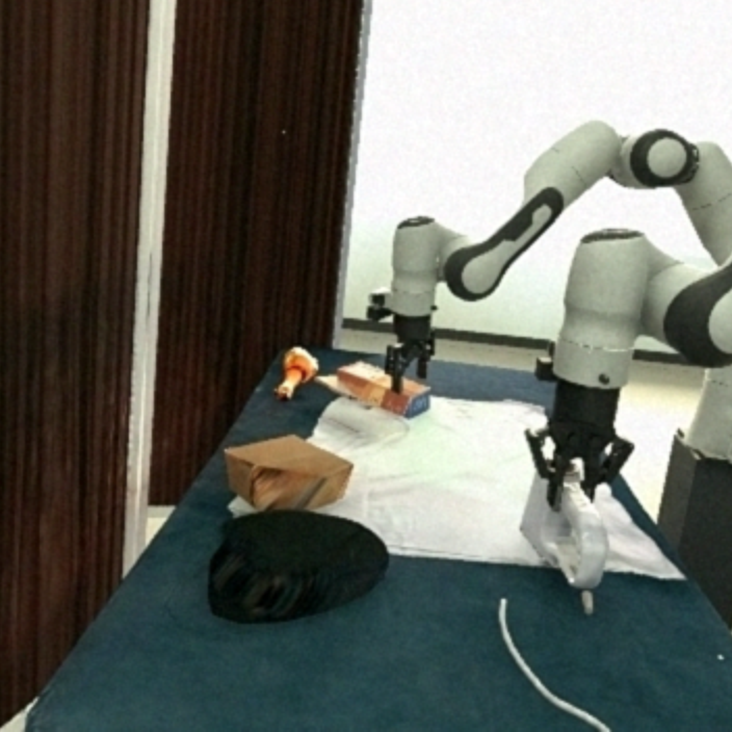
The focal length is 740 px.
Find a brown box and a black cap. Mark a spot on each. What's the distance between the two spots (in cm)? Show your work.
Brown box: at (317, 477), depth ≈ 102.6 cm
Black cap: at (298, 570), depth ≈ 79.9 cm
Gap in the image plane ≈ 5.1 cm
Depth gap = 102.6 - 79.9 = 22.7 cm
Total distance = sqrt(gap in the image plane^2 + depth gap^2) = sqrt(5.1^2 + 22.7^2) = 23.3 cm
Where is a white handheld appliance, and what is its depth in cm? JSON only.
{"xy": [583, 541], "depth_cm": 82.8}
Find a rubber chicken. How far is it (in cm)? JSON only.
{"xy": [300, 364], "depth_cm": 159.2}
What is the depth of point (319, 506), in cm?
104.8
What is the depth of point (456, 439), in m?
1.38
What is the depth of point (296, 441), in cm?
112.8
